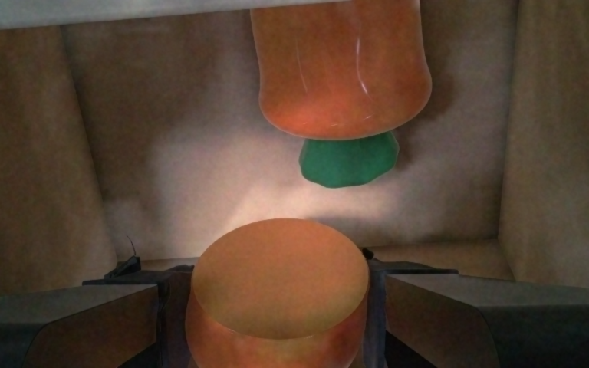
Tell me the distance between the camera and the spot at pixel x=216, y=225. 18.4 cm
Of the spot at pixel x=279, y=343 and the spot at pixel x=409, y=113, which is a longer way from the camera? the spot at pixel x=409, y=113
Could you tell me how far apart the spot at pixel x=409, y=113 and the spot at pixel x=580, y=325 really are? 7.1 cm
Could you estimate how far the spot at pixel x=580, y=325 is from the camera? 6.8 cm
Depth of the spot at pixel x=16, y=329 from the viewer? 7.0 cm
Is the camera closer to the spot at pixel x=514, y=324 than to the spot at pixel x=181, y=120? yes
